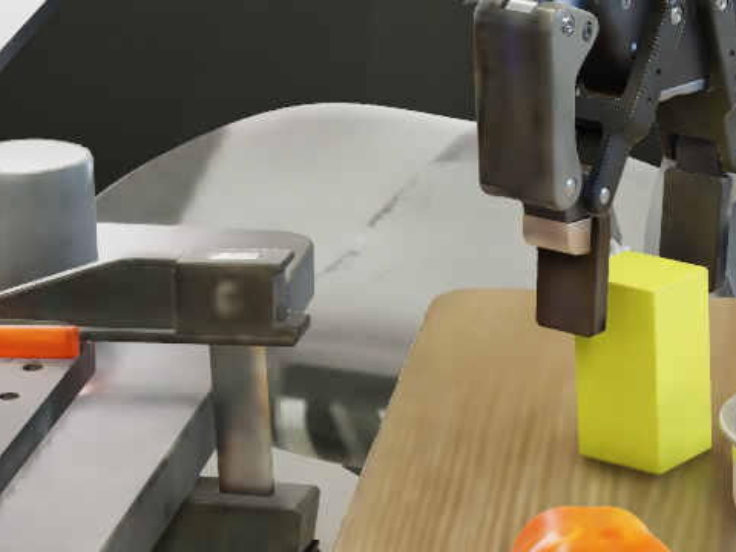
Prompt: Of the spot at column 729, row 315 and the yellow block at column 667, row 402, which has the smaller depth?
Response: In the depth comparison of the spot at column 729, row 315 and the yellow block at column 667, row 402, the closer one is the yellow block at column 667, row 402.

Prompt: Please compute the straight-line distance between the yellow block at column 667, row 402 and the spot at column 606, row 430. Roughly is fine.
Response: The distance from the yellow block at column 667, row 402 to the spot at column 606, row 430 is 0.02 meters.

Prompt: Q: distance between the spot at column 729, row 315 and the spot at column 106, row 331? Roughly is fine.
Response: Between the spot at column 729, row 315 and the spot at column 106, row 331, the distance is 0.26 meters.

